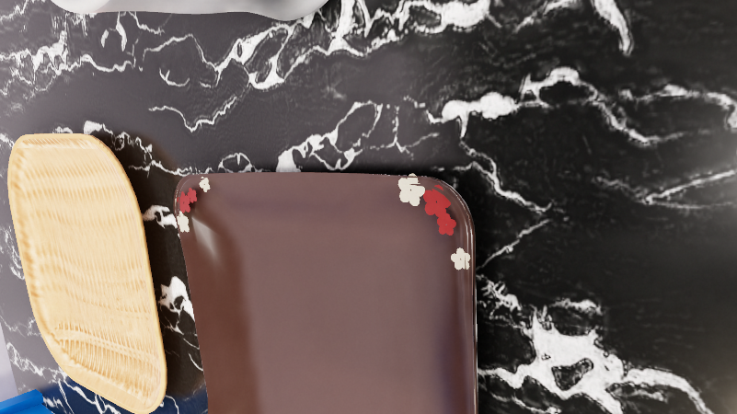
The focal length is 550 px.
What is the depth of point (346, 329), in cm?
26.3
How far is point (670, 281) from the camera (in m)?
0.174
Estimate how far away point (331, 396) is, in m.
0.282
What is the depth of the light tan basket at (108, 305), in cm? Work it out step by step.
Real size ~ 20.1 cm
Edge pixels: (60, 133), (114, 402)
Size in the image = sqrt((114 - 60)**2 + (402 - 133)**2) = 274 px
Depth = focal length * real size / size in the image = 550 * 20.1 / 274 = 40.3 cm
